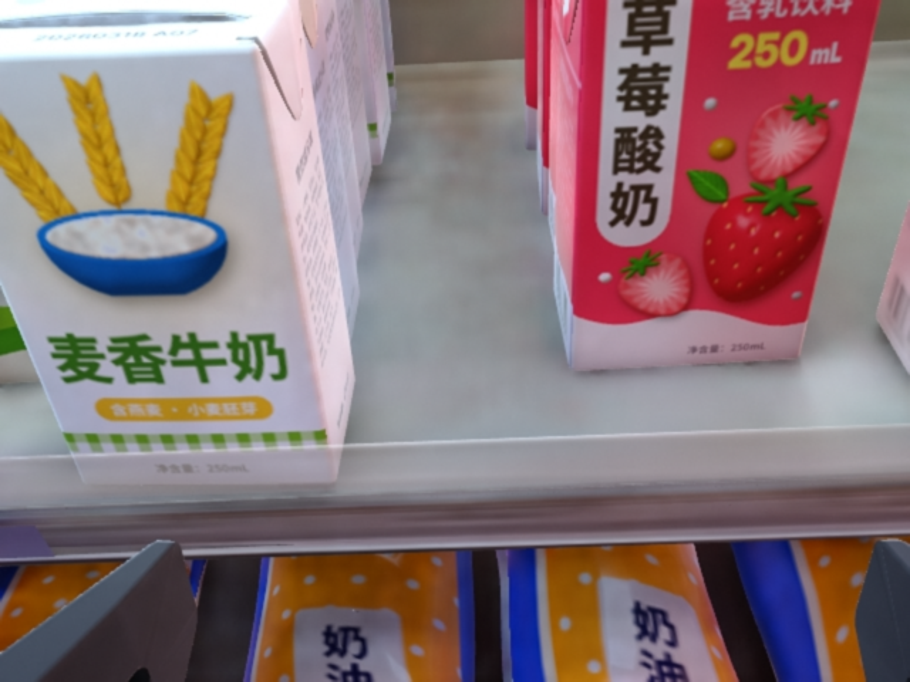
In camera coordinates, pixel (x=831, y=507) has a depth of 224 mm.
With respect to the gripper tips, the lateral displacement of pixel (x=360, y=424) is 40 mm left.
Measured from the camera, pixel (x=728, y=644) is 373 mm away.
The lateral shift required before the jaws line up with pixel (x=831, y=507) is 76 mm right.
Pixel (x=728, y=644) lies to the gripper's right.
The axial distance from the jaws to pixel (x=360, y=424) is 110 mm.
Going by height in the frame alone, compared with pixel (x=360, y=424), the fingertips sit lower.
